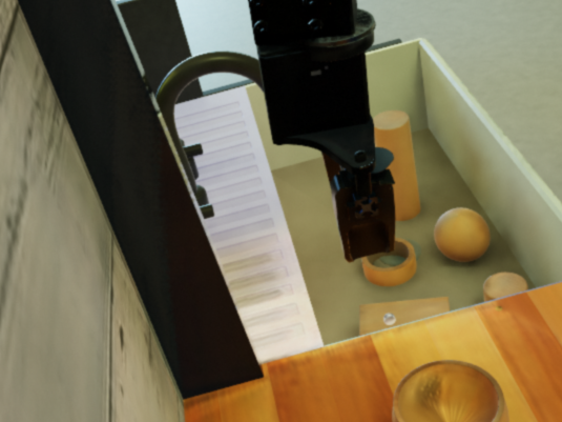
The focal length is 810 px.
Operator: distance from camera to the ring at (390, 278)? Round it.
Robot: Close to 24 in.
Operator: I want to know how far the wooden goblet cup at (461, 415) is from the camera. Round it.
Robot: 14 in from the camera.
Operator: How much distance separates the camera from the wooden ball at (472, 239)? Round it.
Robot: Somewhere near 23 in.
